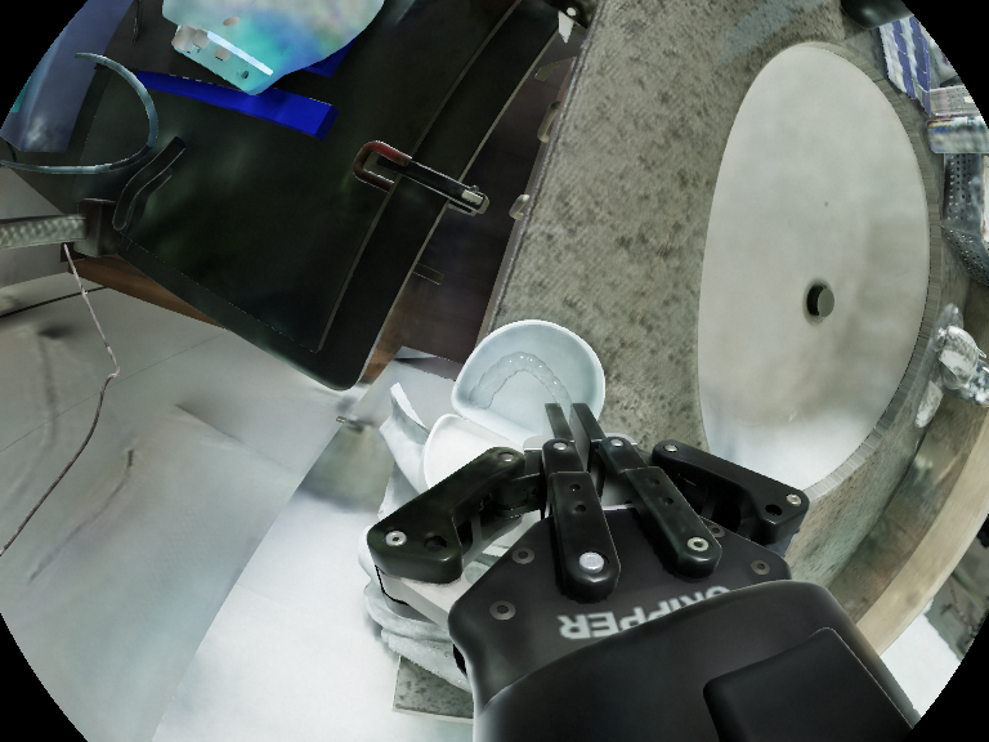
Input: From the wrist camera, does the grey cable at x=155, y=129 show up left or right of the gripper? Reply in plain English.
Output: From what I can see, left.
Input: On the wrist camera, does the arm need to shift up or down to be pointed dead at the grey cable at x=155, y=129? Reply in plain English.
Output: Camera frame says up.
